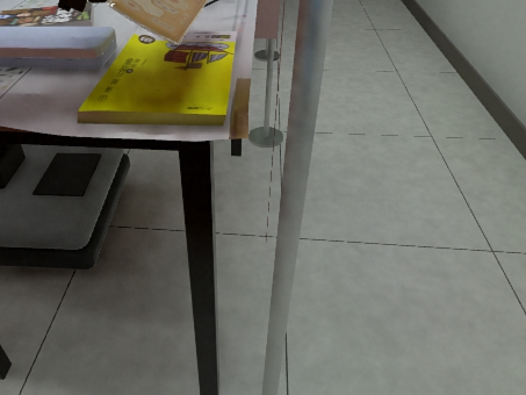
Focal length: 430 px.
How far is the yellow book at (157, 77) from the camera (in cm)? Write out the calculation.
Physical span ≈ 15.9 cm
Edges: (104, 74), (230, 82)
Span in the image = √((230 − 104)² + (82 − 74)²) = 126 px
Distance = focal length × physical span / span in the image = 430 × 15.9 / 126 = 54.3 cm
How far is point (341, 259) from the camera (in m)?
1.25
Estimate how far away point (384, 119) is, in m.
1.84
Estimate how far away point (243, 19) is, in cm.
72.9
